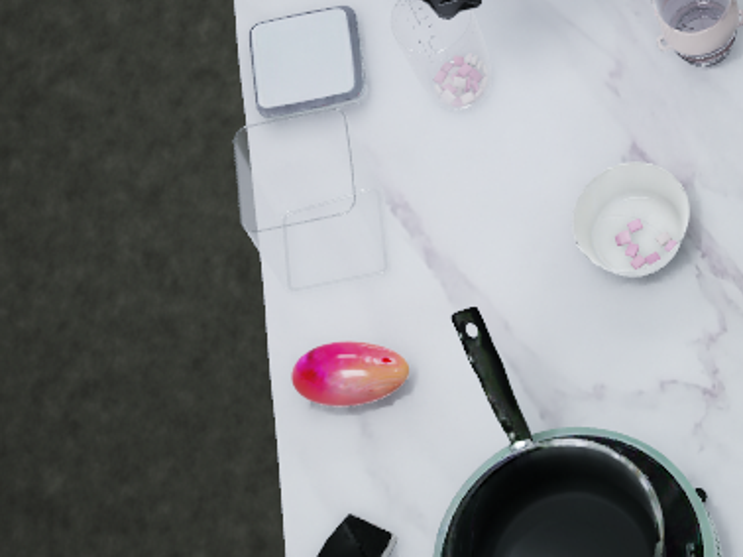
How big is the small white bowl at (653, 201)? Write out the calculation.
Physical size ≈ 11.9 cm
Edges: (604, 269), (656, 165)
Size in the image = √((656 - 604)² + (269 - 165)²) = 116 px
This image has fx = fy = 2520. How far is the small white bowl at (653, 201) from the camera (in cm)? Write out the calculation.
Distance from the camera = focal length · physical size / size in the image = 2520 · 11.9 / 116 = 258.5 cm
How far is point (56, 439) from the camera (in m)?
3.418
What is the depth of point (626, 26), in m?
2.705
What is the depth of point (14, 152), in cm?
362.2
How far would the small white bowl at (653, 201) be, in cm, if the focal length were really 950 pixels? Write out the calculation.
Distance from the camera = focal length · physical size / size in the image = 950 · 11.9 / 116 = 97.5 cm
